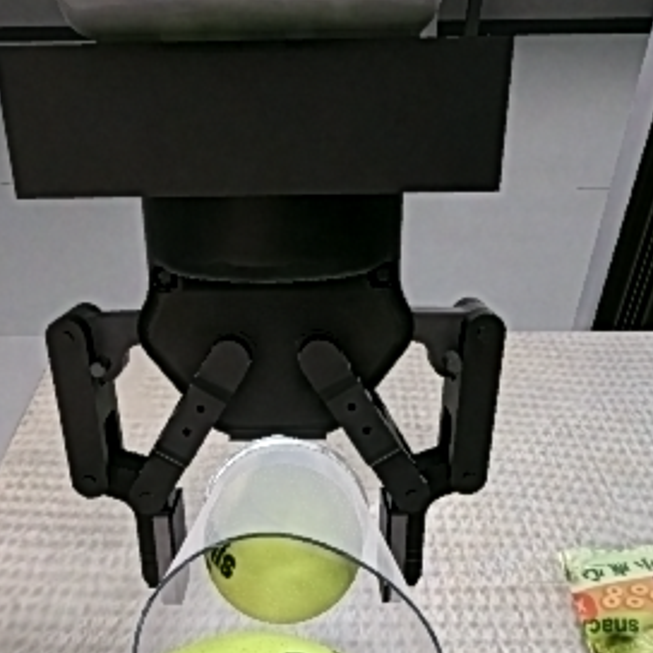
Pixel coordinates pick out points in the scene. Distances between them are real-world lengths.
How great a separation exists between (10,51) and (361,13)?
60 millimetres

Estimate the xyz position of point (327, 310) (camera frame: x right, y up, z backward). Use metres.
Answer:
(0.000, 0.002, -0.210)

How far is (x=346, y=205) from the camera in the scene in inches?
7.20

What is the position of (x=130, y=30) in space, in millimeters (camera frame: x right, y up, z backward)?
(-34, 48, -129)

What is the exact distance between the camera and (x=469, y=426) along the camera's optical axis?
219 mm

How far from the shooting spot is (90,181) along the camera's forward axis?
5.31 inches

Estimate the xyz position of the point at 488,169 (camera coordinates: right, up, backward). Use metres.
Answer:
(0.029, 0.027, -0.137)

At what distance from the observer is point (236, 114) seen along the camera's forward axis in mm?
133

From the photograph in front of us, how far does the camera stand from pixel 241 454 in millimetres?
301

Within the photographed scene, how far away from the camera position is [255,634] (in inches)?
4.63

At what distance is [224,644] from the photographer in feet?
0.37

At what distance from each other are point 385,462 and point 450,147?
0.370 feet

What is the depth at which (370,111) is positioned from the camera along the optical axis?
0.13m

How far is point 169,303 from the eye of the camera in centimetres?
20.8
